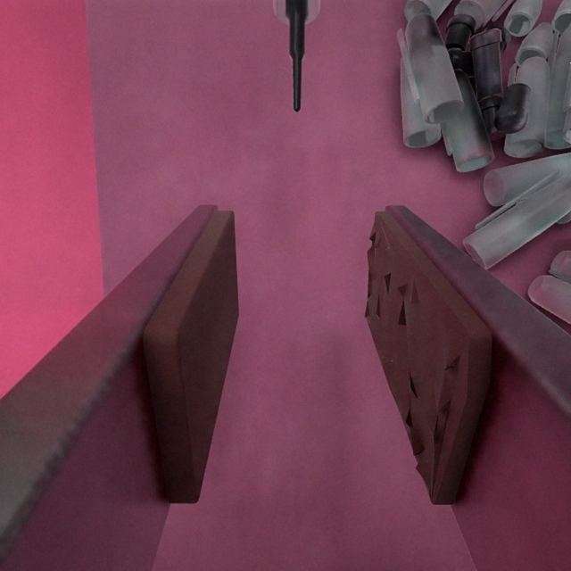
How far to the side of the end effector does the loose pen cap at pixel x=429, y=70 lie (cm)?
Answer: It's 3.6 cm right.
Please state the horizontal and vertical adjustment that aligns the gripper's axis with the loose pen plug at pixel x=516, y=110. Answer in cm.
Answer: Shift 6.1 cm right and 2.5 cm up.
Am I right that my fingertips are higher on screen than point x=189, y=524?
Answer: Yes.
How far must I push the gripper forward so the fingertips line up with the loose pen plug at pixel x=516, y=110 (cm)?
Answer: Something like 5.4 cm.
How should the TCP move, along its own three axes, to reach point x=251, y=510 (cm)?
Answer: Move 1.2 cm left, 7.6 cm down and 0.7 cm forward.
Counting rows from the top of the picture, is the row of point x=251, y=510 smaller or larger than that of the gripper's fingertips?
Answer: The row number is larger for point x=251, y=510.
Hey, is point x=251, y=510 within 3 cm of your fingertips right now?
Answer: No
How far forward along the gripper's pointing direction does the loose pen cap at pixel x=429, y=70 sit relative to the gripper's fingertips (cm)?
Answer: Still 5.6 cm.
